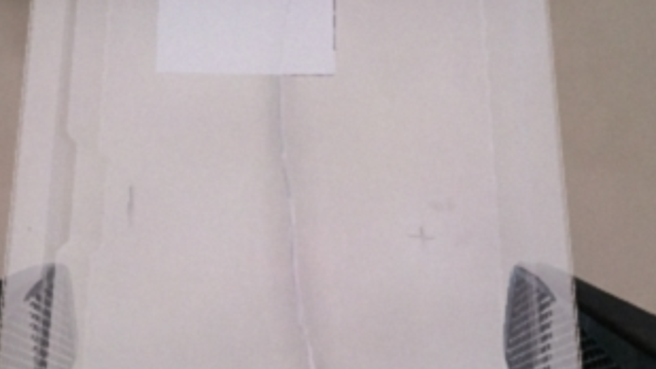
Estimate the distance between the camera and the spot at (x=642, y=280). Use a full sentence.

Along the camera's viewing axis, the spot at (x=642, y=280) is 8.4 in out.

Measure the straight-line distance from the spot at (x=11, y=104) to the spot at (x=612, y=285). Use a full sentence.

The actual distance between the spot at (x=11, y=104) and the spot at (x=612, y=285) is close to 9.0 in.

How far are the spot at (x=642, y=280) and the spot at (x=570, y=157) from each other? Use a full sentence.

The spot at (x=570, y=157) lies at a distance from the spot at (x=642, y=280) of about 2.0 in.

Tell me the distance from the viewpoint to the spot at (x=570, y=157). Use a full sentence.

The image puts the spot at (x=570, y=157) at a depth of 8.5 in.

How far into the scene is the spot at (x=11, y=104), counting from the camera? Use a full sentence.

From where the picture was taken, the spot at (x=11, y=104) is about 8.2 in away.

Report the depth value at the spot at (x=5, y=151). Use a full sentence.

From the lens, the spot at (x=5, y=151) is about 8.1 in away.

